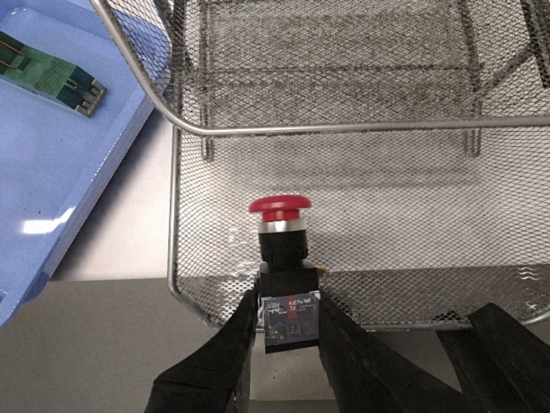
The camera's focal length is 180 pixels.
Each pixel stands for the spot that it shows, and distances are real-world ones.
How far would I have to move to get from the spot at pixel x=81, y=250 to the spot at pixel x=2, y=203 in a straight line? A rough figure will do.
About 10 centimeters.

What is the distance between the camera and the silver mesh rack near x=533, y=17? A rough figure will do.
About 13 centimeters.

What's the camera depth reading for the spot at pixel x=109, y=310? A rough figure will do.
About 91 centimeters.

what is distance of the spot at pixel x=265, y=133 to the camera
A rough figure will do.
About 9 centimeters.

Is the spot at pixel x=474, y=355 more in the foreground than the spot at pixel x=127, y=300?
Yes.

The silver mesh rack near x=533, y=17 and the spot at pixel x=265, y=133: distance? A rough figure will do.
About 23 centimeters.

camera to the spot at pixel x=81, y=250 distance pls
A rough figure will do.
About 18 centimeters.

